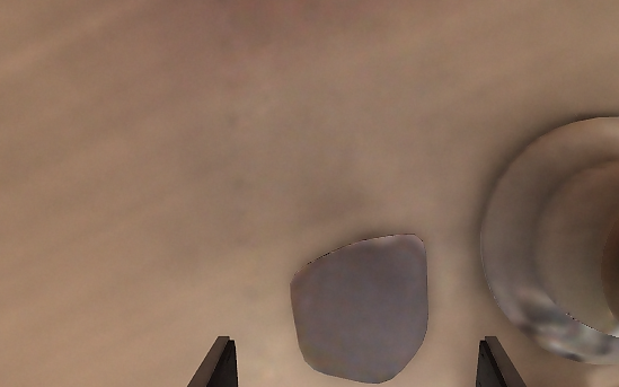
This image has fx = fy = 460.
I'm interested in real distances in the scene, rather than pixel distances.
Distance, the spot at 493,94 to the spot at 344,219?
96 mm
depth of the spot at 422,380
227 mm
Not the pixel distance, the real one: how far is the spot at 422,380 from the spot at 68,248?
190 mm
